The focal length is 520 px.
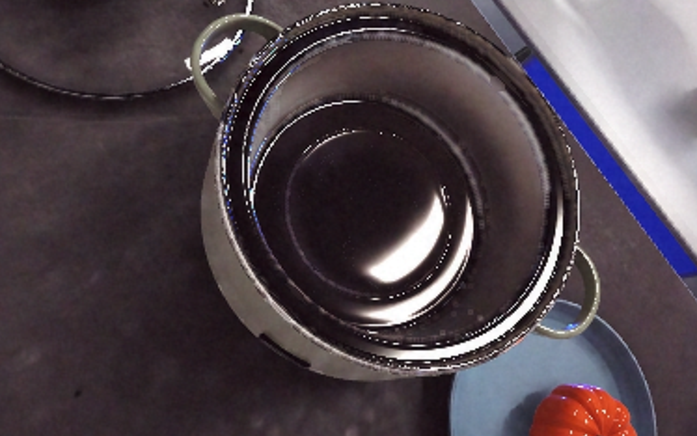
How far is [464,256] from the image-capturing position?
0.41 metres

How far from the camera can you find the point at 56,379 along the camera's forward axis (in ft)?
1.16

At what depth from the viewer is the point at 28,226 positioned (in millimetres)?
373

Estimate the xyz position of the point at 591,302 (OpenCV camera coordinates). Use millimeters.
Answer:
(162, 56, 340)

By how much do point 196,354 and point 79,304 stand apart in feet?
0.29

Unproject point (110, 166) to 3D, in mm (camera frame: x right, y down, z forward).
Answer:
(-180, -39, 398)

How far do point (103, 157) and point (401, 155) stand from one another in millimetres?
229

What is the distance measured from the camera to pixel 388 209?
39.6 centimetres

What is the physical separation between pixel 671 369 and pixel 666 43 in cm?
37.3

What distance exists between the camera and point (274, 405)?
38.7 cm

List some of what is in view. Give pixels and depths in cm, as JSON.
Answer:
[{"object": "green pot", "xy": [459, 237], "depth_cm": 41.2}]

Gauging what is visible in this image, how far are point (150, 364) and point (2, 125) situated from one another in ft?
0.67

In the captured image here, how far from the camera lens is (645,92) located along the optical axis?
56.8cm

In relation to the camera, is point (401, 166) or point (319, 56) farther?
point (401, 166)

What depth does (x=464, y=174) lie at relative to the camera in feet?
1.40

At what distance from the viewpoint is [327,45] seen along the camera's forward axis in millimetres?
331

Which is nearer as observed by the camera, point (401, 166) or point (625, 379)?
point (401, 166)

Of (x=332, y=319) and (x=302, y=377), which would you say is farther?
(x=302, y=377)
